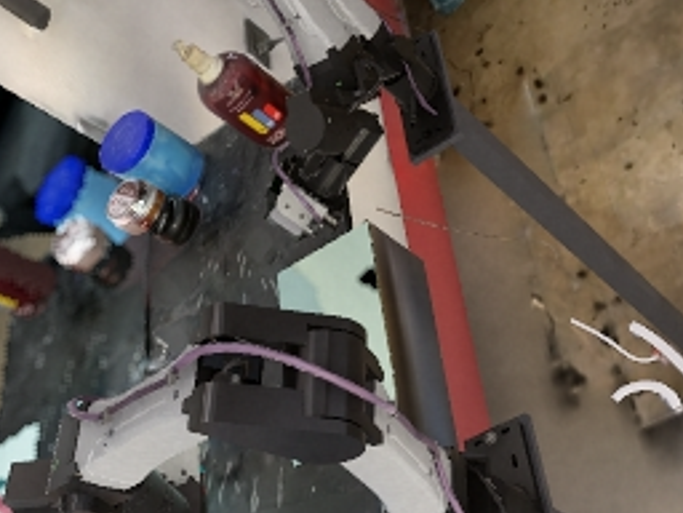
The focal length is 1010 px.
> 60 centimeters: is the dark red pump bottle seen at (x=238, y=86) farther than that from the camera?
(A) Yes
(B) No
(A)
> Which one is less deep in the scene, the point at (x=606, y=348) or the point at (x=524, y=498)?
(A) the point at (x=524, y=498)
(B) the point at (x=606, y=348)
(A)
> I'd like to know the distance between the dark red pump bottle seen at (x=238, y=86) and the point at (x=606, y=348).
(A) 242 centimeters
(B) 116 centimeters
(B)
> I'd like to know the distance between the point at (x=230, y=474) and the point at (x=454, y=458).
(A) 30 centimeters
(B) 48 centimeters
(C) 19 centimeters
(B)
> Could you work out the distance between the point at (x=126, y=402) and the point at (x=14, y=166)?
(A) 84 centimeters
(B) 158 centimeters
(A)
